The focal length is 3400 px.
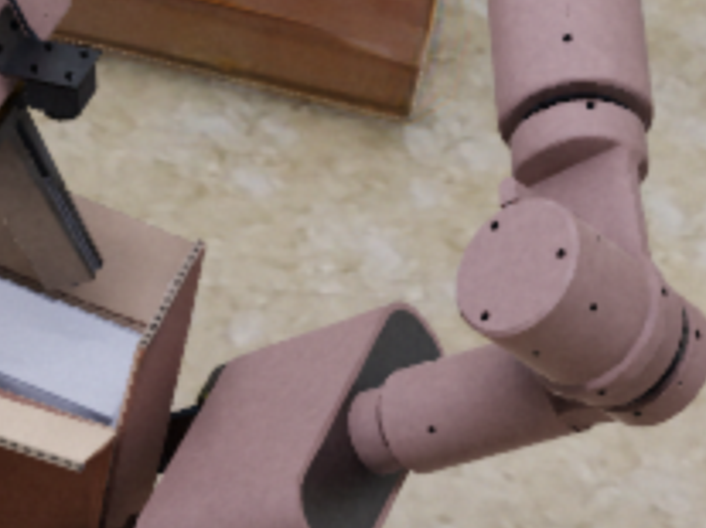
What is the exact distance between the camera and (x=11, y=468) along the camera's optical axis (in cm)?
151.7

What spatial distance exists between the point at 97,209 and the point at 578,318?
0.31 meters

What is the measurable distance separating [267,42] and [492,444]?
1.22 m

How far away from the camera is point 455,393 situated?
1429 mm

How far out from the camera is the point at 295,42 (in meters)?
2.62

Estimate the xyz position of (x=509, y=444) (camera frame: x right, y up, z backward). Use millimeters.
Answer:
(66, -76, -1430)

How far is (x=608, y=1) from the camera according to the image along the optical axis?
142.8 centimetres

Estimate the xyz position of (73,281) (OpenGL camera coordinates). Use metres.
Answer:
(-0.122, -0.007, -1.482)

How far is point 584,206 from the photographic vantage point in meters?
1.40

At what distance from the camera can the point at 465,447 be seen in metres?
1.44

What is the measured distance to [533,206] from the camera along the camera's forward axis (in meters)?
1.34

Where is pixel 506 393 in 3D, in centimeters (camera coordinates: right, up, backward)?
(6.4, -5.4, -141.4)

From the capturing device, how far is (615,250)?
1351mm

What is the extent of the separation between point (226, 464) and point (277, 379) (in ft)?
0.19

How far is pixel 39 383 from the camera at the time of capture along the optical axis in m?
1.50
